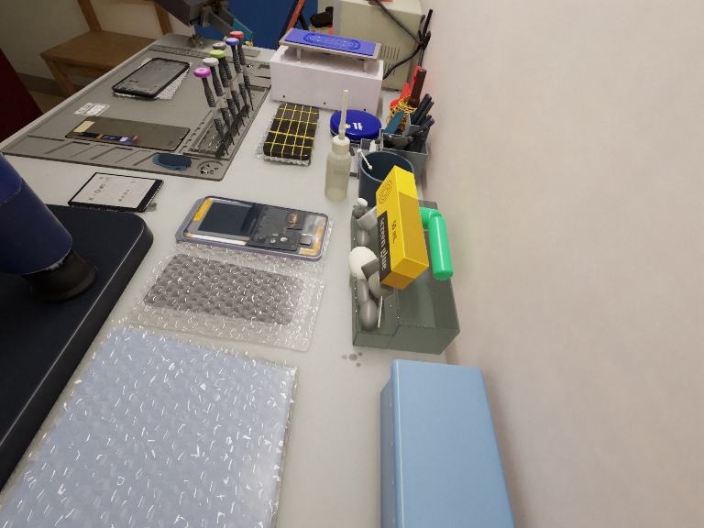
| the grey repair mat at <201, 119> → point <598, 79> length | 56 cm |
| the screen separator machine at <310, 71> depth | 56 cm |
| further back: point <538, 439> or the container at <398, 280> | The container at <398, 280> |
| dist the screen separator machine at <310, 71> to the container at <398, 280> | 48 cm |
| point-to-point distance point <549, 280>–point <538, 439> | 9 cm |
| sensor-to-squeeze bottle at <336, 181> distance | 41 cm |
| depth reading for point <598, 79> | 17 cm |
